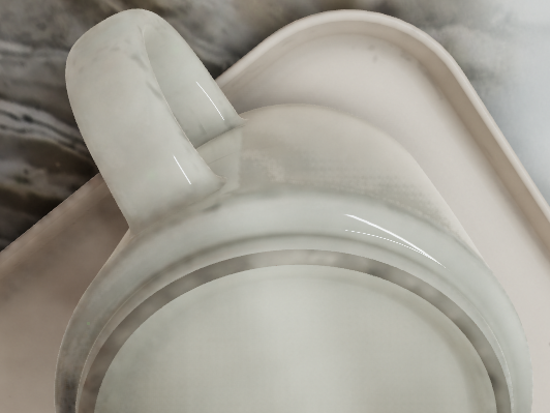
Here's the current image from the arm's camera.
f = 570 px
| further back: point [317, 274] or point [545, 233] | Point [545, 233] |
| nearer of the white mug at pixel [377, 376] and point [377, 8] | The white mug at pixel [377, 376] |
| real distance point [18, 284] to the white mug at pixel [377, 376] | 4.9 inches |
